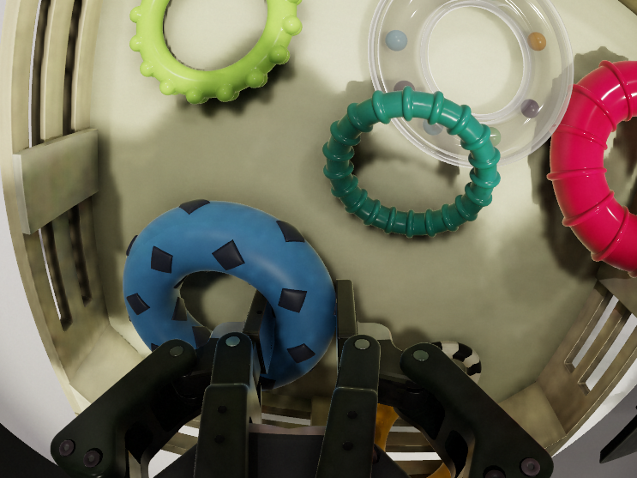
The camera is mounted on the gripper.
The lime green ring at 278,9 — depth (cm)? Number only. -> 9.8
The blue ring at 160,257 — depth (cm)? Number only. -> 11.5
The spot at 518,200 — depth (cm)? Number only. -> 13.7
